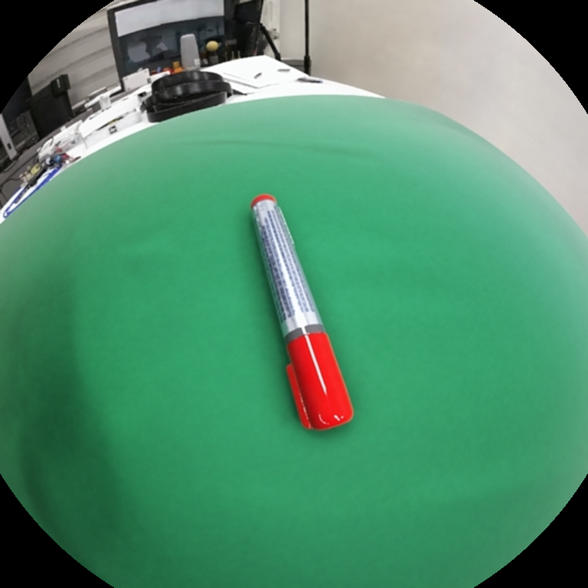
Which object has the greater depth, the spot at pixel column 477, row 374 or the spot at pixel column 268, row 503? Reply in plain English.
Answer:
The farther one is the spot at pixel column 477, row 374.
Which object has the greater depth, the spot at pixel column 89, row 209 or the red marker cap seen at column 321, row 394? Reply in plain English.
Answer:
The farther one is the spot at pixel column 89, row 209.
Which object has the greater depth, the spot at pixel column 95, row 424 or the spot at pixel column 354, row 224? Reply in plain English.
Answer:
The farther one is the spot at pixel column 354, row 224.
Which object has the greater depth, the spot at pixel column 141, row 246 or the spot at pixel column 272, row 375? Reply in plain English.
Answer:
The farther one is the spot at pixel column 141, row 246.
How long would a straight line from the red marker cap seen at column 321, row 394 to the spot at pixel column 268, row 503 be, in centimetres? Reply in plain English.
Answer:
About 5.1 cm, straight-line.
